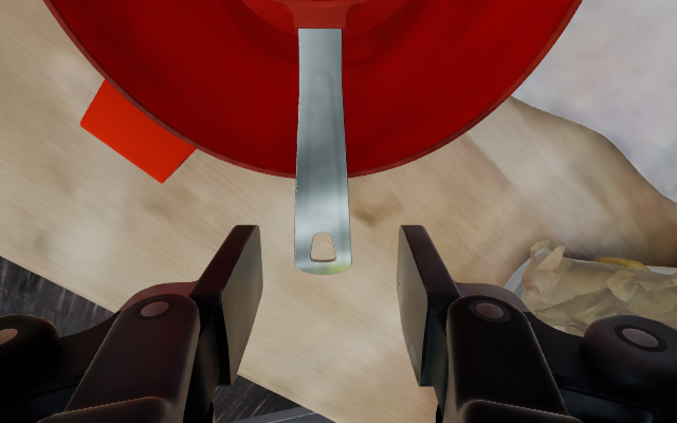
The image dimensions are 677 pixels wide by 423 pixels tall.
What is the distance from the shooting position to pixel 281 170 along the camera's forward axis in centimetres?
10.9

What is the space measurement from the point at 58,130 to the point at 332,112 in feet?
0.555

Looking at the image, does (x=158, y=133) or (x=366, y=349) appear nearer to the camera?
(x=158, y=133)

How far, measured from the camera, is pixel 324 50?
9.7cm

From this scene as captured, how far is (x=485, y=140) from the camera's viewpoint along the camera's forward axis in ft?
0.623

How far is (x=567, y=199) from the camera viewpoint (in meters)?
0.210

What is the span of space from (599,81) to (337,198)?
150mm

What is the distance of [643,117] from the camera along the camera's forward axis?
176 mm

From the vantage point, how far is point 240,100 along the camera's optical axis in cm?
13.5

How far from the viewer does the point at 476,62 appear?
118 mm

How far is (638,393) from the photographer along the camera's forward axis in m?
0.044

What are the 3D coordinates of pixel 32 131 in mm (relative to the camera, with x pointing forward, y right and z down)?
(186, -162, -42)

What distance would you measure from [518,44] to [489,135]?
0.091 m

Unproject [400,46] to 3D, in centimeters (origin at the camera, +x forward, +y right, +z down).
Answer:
(15.2, 2.7, -7.2)

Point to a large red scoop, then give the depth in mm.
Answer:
[313,177], 108 mm

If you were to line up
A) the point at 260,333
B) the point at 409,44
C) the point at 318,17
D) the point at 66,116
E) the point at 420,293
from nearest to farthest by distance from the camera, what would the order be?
the point at 420,293
the point at 318,17
the point at 409,44
the point at 66,116
the point at 260,333

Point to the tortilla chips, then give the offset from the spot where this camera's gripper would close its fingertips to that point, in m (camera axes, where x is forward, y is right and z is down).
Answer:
(542, 286), offset (0.109, 0.125, 0.032)

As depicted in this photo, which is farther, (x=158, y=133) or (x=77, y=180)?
(x=77, y=180)

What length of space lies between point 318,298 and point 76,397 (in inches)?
8.57
